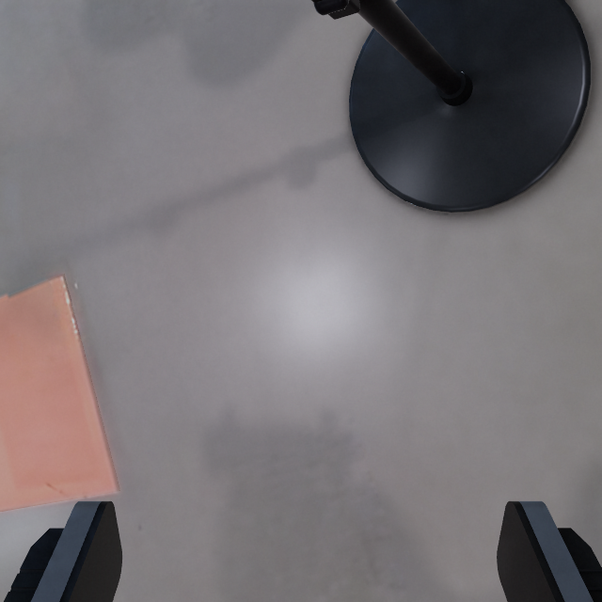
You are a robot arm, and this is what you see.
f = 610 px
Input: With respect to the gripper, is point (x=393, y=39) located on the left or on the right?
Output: Right.
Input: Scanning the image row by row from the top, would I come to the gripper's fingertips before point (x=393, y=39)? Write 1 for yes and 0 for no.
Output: 0.
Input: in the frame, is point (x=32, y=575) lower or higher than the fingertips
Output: Lower.
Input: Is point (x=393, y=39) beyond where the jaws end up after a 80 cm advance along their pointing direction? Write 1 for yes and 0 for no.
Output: 0
